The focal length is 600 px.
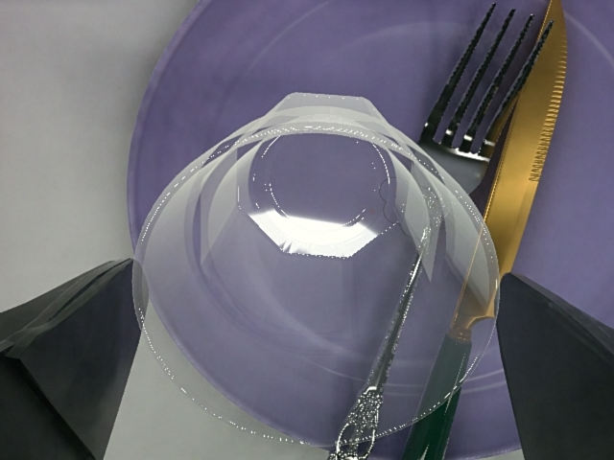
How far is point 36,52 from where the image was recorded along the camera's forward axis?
21.0 centimetres

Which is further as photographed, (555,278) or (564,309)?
(555,278)

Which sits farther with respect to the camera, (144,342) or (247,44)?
(144,342)

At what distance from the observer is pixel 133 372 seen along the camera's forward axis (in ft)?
0.857

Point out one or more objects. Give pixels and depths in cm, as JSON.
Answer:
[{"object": "silver fork", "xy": [460, 160], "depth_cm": 21.0}, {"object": "clear glass", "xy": [310, 254], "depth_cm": 22.0}]

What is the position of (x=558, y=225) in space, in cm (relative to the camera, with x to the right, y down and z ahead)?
(9.2, -0.2, 22.0)

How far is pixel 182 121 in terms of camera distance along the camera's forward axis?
0.204 m

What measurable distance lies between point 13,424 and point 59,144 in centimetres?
14.7

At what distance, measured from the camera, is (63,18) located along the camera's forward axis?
0.673ft

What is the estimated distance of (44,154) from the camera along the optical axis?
0.225m

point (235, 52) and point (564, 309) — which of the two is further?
point (235, 52)

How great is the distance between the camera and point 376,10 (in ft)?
0.638

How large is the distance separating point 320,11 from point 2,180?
0.446ft

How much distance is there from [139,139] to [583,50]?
0.479ft

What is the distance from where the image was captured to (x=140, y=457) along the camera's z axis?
0.280 m

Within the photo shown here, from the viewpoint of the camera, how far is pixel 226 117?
0.689 feet

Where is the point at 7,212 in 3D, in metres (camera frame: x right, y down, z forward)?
(-0.117, -0.007, 0.235)

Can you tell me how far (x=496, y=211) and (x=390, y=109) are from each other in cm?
5.0
